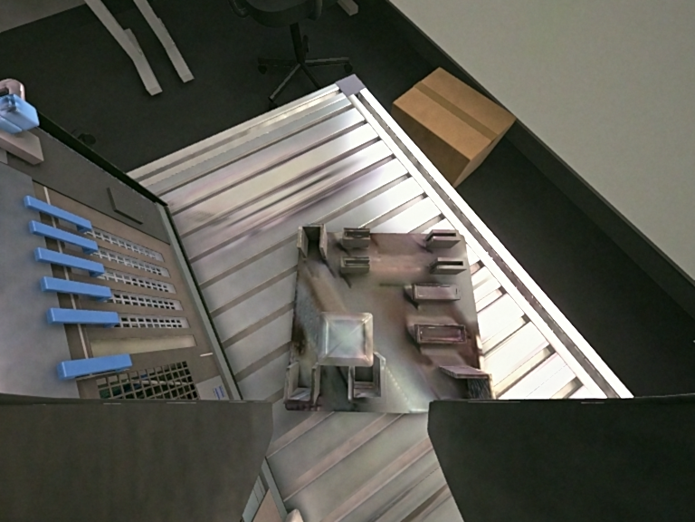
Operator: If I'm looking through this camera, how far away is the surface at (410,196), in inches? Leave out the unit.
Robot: 12.4
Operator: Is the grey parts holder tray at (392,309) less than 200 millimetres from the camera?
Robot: nope
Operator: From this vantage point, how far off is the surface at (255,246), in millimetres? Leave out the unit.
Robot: 293
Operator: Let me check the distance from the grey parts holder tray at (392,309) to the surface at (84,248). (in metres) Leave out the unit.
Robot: 0.276
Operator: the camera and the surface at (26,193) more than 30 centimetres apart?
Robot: nope
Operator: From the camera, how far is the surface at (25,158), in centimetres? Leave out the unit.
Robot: 15.2
